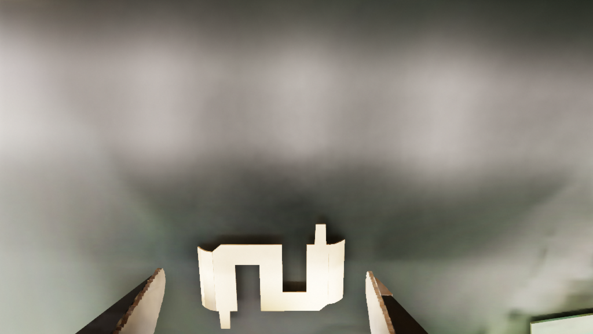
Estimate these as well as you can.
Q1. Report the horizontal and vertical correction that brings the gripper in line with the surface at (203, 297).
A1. 1.3 centimeters to the left, 0.9 centimeters down.

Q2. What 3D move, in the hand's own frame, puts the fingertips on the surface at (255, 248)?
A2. 0.2 centimeters to the left, 0.4 centimeters up, 0.6 centimeters forward.

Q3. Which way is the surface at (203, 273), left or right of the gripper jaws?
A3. Left.

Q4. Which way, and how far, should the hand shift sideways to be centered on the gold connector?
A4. 0.9 centimeters to the left.

